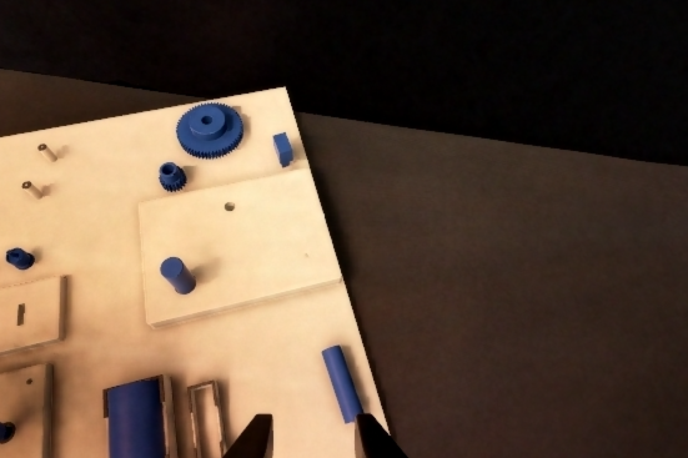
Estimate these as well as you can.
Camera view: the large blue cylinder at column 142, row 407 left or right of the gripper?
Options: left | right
left

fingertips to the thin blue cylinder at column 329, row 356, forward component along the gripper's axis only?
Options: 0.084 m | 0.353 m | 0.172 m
0.172 m

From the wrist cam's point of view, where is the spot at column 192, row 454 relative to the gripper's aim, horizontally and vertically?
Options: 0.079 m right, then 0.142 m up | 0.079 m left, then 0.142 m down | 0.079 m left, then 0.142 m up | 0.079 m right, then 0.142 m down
0.079 m left, then 0.142 m down

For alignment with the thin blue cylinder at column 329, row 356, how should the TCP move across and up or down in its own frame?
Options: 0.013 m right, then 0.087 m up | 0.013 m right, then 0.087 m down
0.013 m right, then 0.087 m down

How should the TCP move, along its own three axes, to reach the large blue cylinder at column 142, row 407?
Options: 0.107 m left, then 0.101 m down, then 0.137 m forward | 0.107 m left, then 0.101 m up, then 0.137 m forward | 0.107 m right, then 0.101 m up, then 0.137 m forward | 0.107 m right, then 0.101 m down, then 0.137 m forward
0.107 m left, then 0.101 m down, then 0.137 m forward

